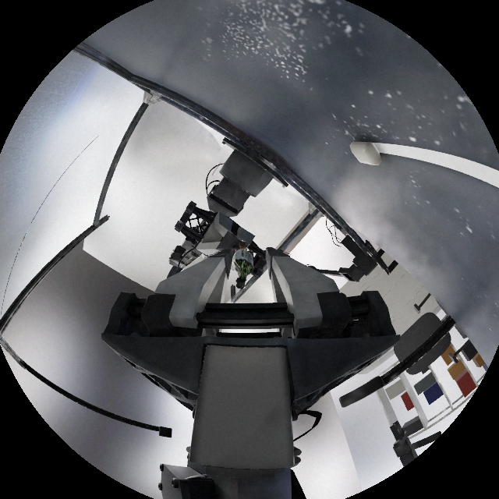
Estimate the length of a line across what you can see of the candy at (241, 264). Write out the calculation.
Physical span: about 1.8 cm
Edge pixels: (233, 266), (253, 262)
Span in pixels = sqrt((253 - 233)^2 + (266 - 262)^2) = 20 px
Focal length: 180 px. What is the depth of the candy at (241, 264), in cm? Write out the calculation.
Distance = focal length * physical span / span in pixels = 180 * 1.8 / 20 = 16.2 cm
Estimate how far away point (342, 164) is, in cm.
15.6
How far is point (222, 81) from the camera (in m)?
0.135
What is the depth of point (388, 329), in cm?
6.7
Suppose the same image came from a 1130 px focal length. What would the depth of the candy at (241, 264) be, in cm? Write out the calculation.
Distance = focal length * physical span / span in pixels = 1130 * 1.8 / 20 = 101.7 cm
